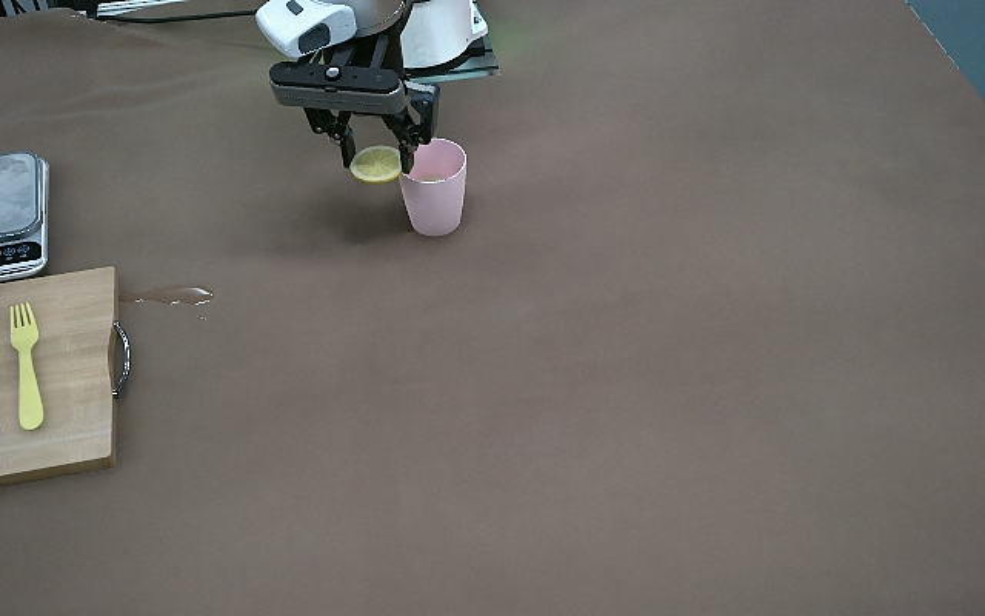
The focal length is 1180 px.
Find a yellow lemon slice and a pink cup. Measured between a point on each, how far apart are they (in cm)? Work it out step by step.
Yellow lemon slice: at (379, 168), depth ≈ 120.8 cm
Pink cup: at (439, 211), depth ≈ 126.1 cm
Offset in the image plane ≈ 7.1 cm
Depth offset = 126.1 − 120.8 = 5.3 cm
Total distance = √(offset in the image plane² + depth offset²) = √(7.1² + 5.3²) = 8.9 cm
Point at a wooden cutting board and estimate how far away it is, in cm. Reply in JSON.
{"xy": [83, 442], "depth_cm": 108.7}
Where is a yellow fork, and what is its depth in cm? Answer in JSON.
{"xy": [33, 404], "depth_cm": 111.3}
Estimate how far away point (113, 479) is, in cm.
108.0
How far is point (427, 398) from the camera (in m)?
1.138
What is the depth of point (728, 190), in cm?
134.0
